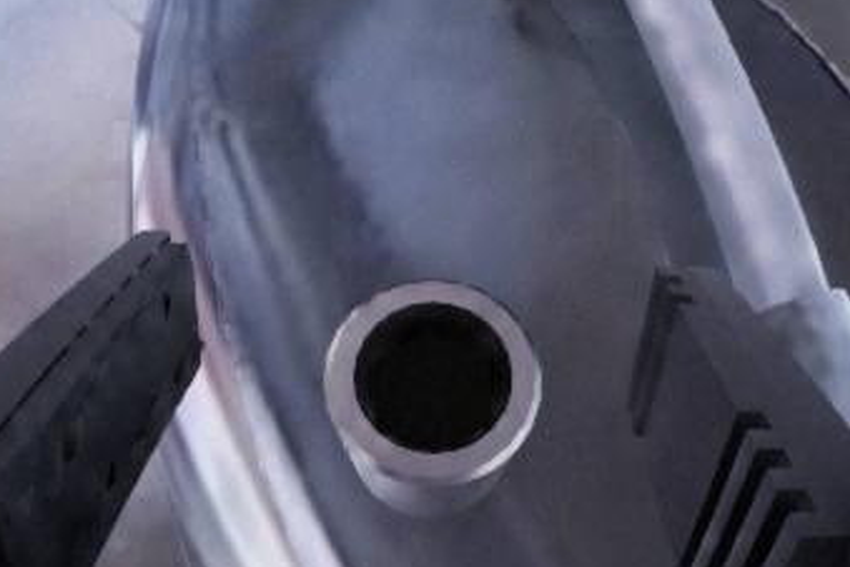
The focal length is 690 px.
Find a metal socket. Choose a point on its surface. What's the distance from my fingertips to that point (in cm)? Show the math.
Where the fingertips would meet: pixel (422, 319), depth ≈ 6.9 cm
Metal socket: pixel (455, 397), depth ≈ 8.8 cm
Ahead = object depth − fingertip depth = 8.8 − 6.9 = 1.9 cm
Right of the fingertips ≈ 0.3 cm
Down from the fingertips ≈ 0.9 cm
Distance = √(ahead² + right² + down²) = √(1.9² + 0.3² + 0.9²) = 2.1 cm
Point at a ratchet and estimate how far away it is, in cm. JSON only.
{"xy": [763, 259], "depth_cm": 10.8}
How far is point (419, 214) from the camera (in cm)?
12.9
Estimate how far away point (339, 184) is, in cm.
13.3
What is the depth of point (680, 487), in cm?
5.4
